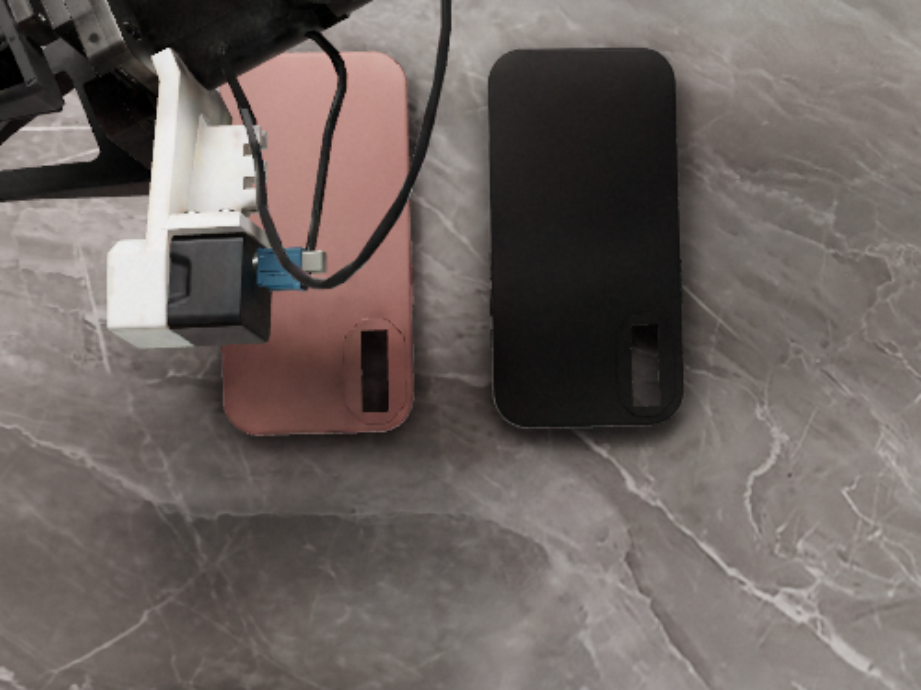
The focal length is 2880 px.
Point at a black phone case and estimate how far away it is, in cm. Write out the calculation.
Pixel: (588, 133)
Endpoints: (580, 48), (588, 426)
Apparent span = √((588 − 580)² + (426 − 48)²) = 378 px
Actual span ≈ 15.0 cm
Distance = focal length × actual span / apparent span = 2880 × 15.0 / 378 = 114.3 cm
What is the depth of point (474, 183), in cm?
114.8
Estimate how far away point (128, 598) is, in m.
1.118
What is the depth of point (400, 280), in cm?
113.1
